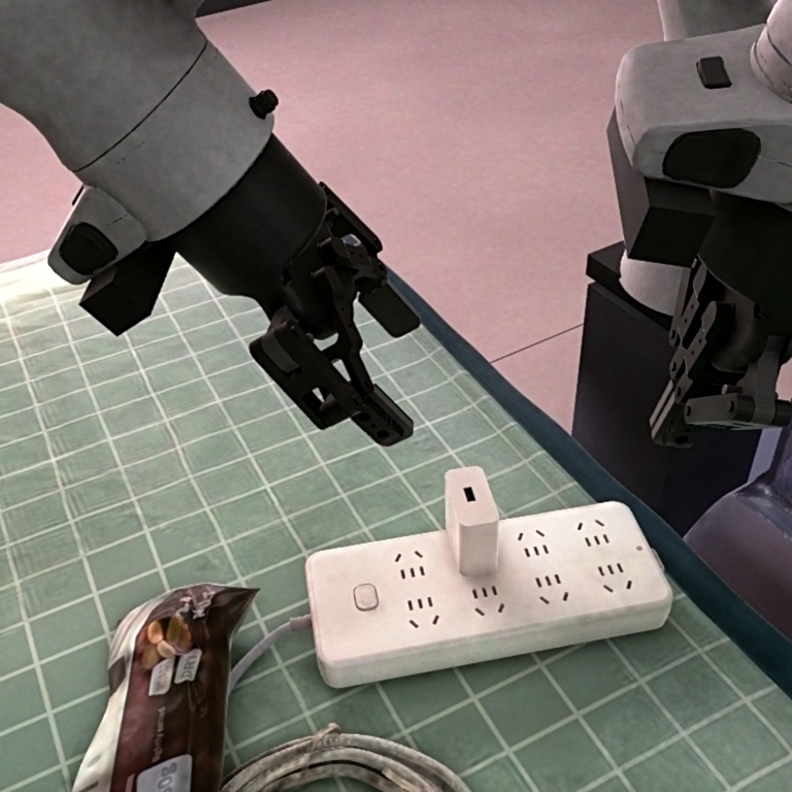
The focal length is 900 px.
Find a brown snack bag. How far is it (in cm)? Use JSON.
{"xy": [178, 636], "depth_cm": 55.2}
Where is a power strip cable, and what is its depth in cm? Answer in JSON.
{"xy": [236, 672], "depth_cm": 56.1}
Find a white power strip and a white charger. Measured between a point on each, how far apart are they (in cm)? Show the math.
White power strip: at (395, 589), depth ≈ 57.5 cm
White charger: at (462, 510), depth ≈ 55.8 cm
Gap across the image ≈ 6.7 cm
Depth gap = 57.5 - 55.8 = 1.7 cm
Straight-line distance = √(gap across the image² + depth gap²) = √(6.7² + 1.7²) = 6.9 cm
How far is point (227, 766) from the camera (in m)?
0.522
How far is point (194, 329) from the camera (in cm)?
86.0
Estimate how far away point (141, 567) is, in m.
0.639
